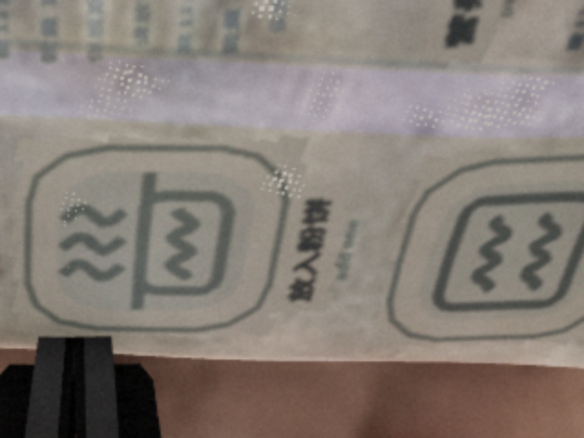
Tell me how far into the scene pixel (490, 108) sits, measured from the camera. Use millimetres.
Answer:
148 millimetres.
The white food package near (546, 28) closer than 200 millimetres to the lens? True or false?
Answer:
True.
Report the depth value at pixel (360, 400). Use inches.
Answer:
8.7 inches.
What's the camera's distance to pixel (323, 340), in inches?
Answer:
6.7 inches.
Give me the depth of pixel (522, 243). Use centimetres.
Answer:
16.5 centimetres.
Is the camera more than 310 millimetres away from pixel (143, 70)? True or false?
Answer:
False.
